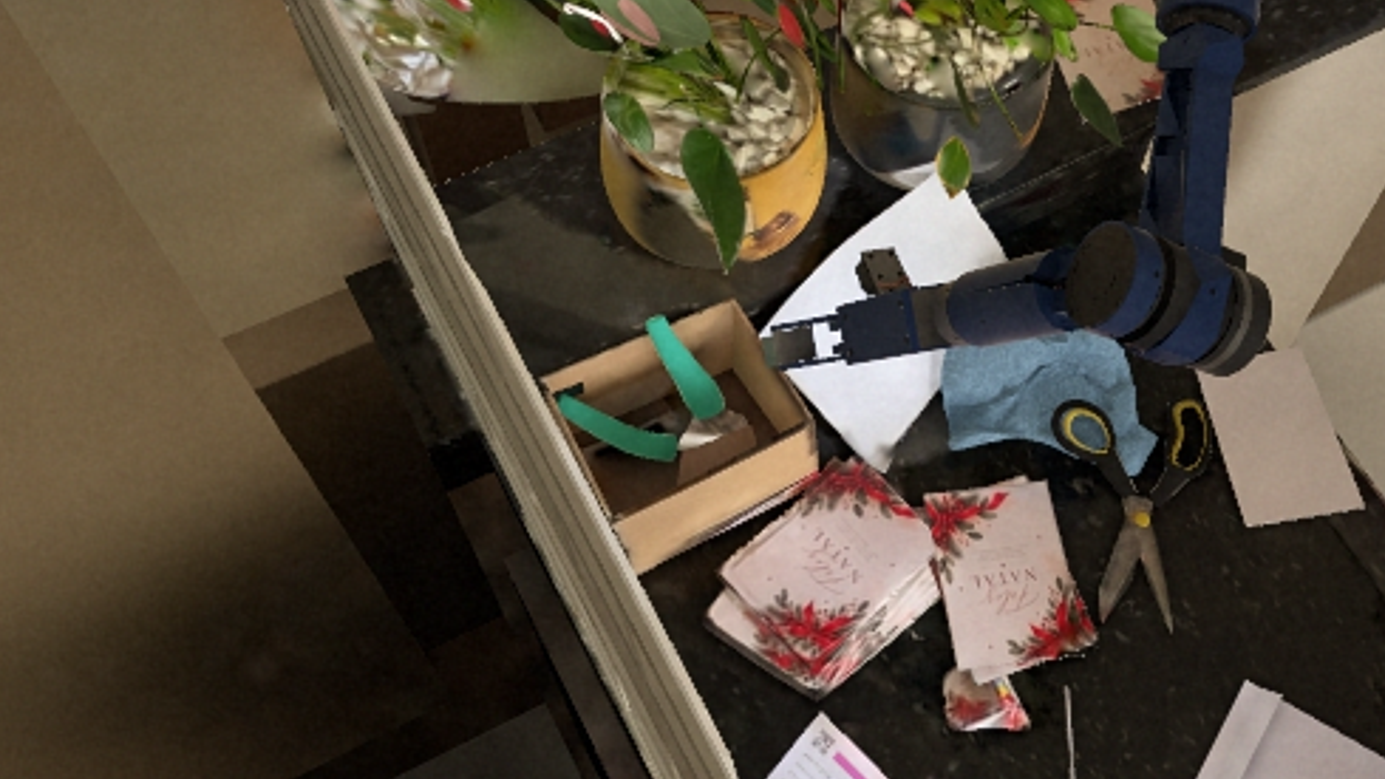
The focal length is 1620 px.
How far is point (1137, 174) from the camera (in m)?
1.441
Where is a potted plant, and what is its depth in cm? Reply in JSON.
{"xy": [933, 21], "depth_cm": 124.1}
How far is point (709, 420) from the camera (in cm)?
127.7
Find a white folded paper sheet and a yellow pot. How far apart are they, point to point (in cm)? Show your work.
White folded paper sheet: pixel (1309, 771), depth ~ 121.3 cm
Yellow pot: pixel (732, 100), depth ~ 120.4 cm
Gap in the image plane ~ 66.2 cm
Depth gap = 121.3 - 120.4 = 0.9 cm
Total distance = sqrt(gap in the image plane**2 + depth gap**2) = sqrt(66.2**2 + 0.9**2) = 66.2 cm
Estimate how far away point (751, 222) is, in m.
1.212
